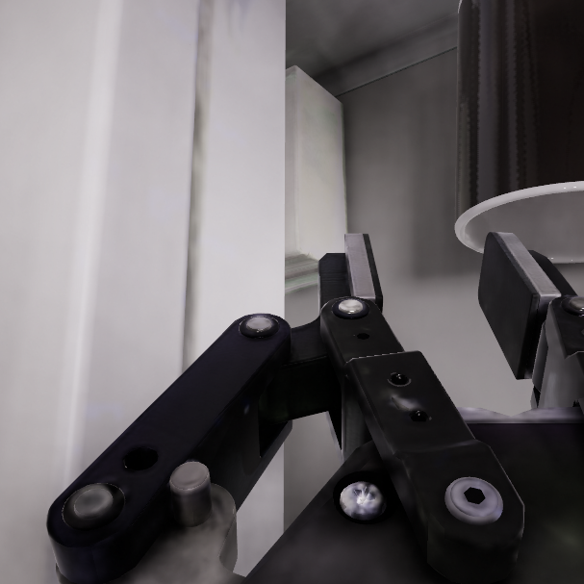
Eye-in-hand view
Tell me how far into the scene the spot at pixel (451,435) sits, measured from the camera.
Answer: 8.3 cm, roughly.
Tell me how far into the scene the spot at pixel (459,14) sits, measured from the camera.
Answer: 25.5 cm, roughly.
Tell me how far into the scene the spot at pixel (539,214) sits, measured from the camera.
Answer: 27.4 cm, roughly.
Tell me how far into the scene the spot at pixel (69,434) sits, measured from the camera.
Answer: 14.1 cm, roughly.
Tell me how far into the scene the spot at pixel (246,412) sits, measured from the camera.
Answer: 10.7 cm, roughly.
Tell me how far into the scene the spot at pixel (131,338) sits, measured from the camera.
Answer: 15.7 cm, roughly.
